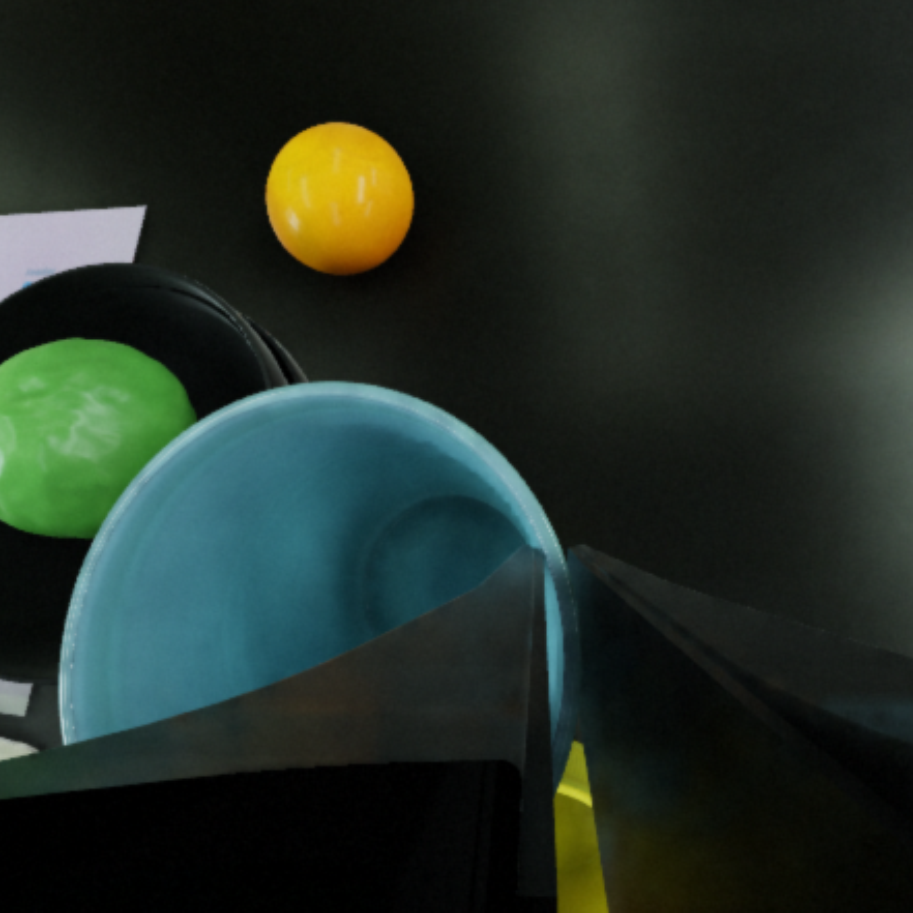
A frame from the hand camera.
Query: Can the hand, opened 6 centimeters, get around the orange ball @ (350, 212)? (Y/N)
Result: N
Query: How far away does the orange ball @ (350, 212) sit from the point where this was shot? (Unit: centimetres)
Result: approximately 27.3 centimeters
